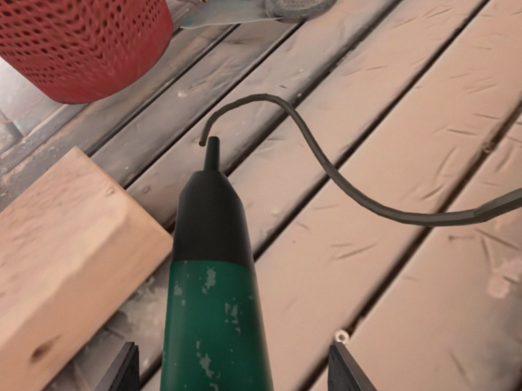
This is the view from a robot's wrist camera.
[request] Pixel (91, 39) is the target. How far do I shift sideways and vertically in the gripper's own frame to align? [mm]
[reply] Shift 140 mm to the left and 214 mm up.
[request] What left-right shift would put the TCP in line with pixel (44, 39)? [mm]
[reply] 178 mm to the left.
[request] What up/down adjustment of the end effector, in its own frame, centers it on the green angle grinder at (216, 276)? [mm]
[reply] It's 32 mm up.
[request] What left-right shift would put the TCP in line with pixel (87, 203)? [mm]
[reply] 88 mm to the left.
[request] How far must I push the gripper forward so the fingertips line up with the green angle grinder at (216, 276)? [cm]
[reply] I'd say 3.1 cm.
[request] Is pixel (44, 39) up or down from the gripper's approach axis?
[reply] To aim directly at pixel (44, 39), the end effector must shift, in its own frame, up.
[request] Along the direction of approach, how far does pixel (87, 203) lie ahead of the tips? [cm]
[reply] That'd be 5.4 cm.
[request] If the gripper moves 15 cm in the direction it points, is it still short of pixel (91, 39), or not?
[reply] Yes
